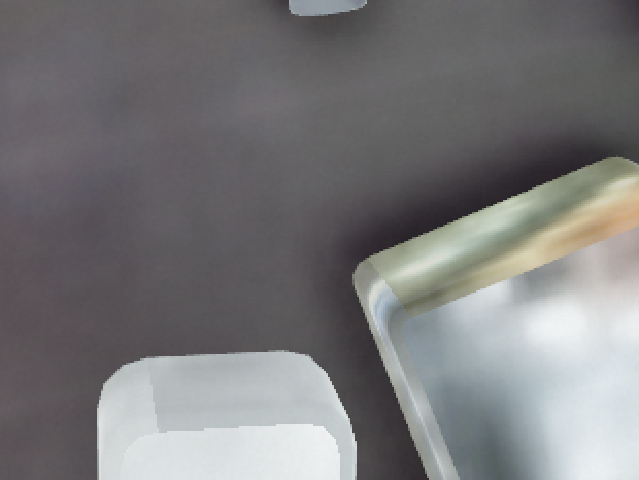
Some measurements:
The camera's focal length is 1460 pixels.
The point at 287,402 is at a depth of 0.107 meters.
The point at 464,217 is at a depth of 0.198 meters.
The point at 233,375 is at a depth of 0.112 meters.
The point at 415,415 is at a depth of 0.186 meters.
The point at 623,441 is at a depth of 0.180 meters.
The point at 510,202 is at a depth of 0.197 meters.
